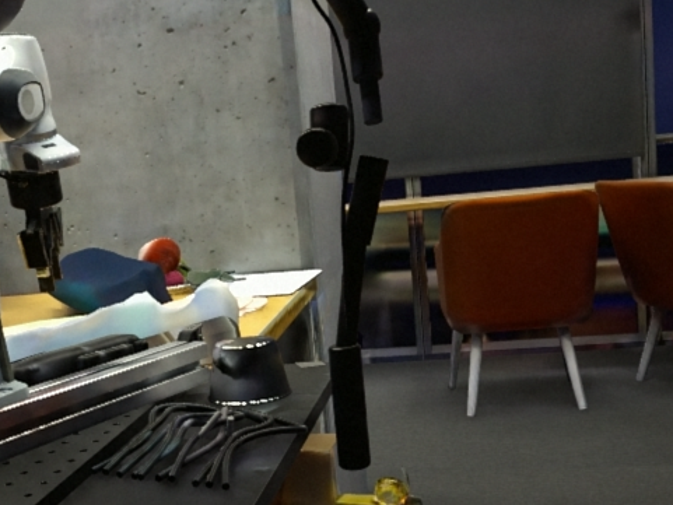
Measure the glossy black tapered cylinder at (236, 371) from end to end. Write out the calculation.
True size ~ 6.8 cm
Endpoints: (211, 375), (283, 366)
Apparent size = sqrt((283 - 211)**2 + (375 - 366)**2) = 73 px
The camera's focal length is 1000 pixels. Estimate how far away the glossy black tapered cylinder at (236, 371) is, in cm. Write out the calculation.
Distance = focal length * true size / apparent size = 1000 * 6.8 / 73 = 93.2 cm
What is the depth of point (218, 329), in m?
1.180
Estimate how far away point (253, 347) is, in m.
0.909
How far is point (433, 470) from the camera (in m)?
2.997
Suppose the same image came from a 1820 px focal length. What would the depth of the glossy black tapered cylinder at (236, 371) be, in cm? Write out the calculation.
Distance = focal length * true size / apparent size = 1820 * 6.8 / 73 = 169.5 cm
